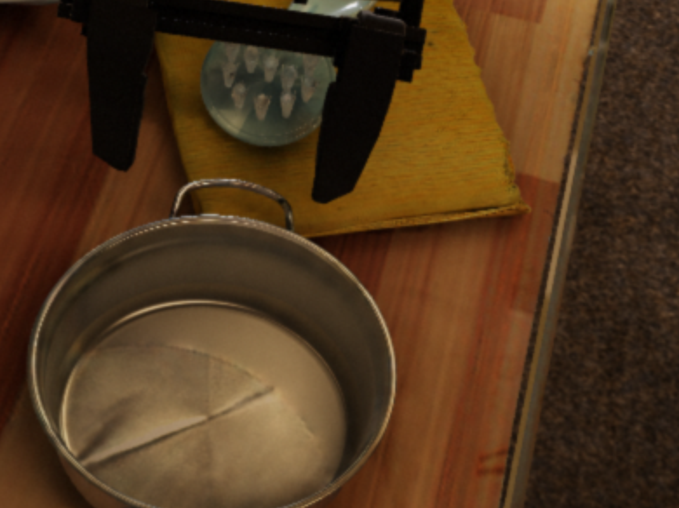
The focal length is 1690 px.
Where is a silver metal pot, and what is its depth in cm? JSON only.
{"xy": [230, 343], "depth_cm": 48.2}
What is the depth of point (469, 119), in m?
0.52
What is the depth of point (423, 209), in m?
0.51
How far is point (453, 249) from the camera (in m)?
0.51
